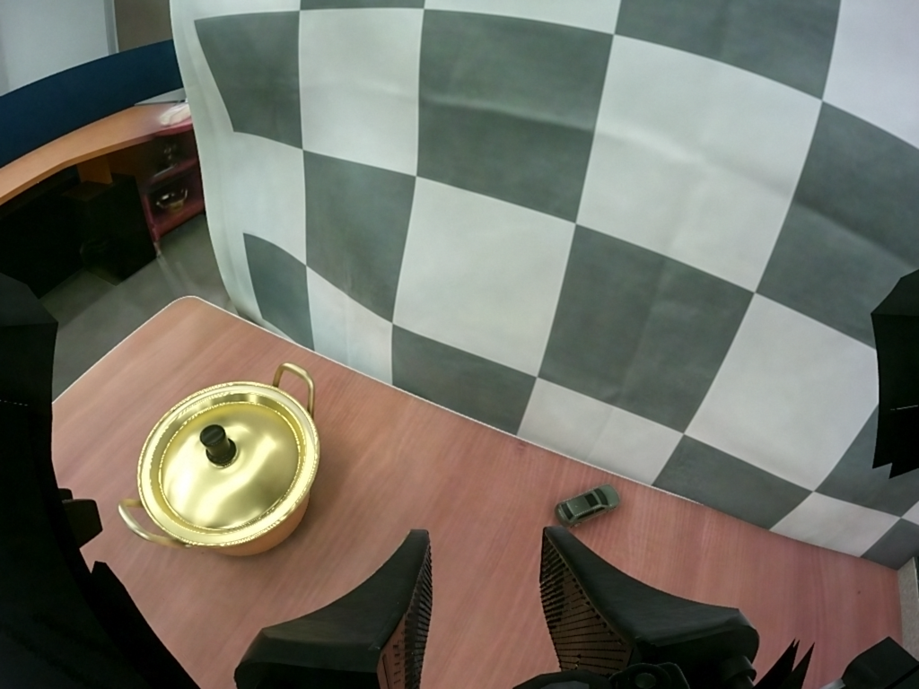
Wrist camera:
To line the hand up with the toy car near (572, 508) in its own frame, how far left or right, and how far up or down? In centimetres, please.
9.4 cm right; 12.0 cm down
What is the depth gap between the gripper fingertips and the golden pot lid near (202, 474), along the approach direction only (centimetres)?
about 18.2 cm
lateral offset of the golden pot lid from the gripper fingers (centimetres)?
21.8 cm left
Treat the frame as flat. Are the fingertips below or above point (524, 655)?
above
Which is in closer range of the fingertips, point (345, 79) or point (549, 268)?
point (549, 268)
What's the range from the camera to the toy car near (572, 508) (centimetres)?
about 37.2 cm
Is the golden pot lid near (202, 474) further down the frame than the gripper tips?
no
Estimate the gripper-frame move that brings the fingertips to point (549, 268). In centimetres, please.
6.9 cm right; 9.2 cm up; 26.1 cm forward
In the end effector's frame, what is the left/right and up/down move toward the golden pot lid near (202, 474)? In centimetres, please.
21.8 cm left; 7.0 cm down
